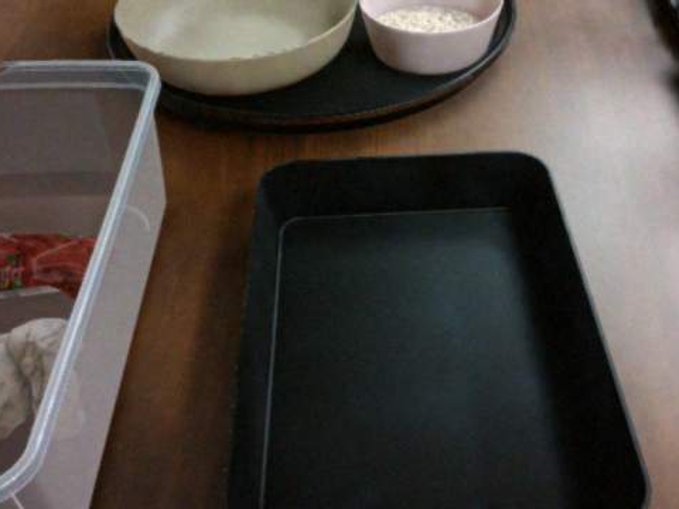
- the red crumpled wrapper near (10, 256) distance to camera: 51.5 cm
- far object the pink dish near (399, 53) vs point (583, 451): the pink dish near (399, 53)
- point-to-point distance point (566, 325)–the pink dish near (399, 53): 29.7 cm
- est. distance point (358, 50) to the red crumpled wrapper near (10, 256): 34.8 cm
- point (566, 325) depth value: 46.1 cm
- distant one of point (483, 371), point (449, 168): point (449, 168)
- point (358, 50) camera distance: 71.8 cm
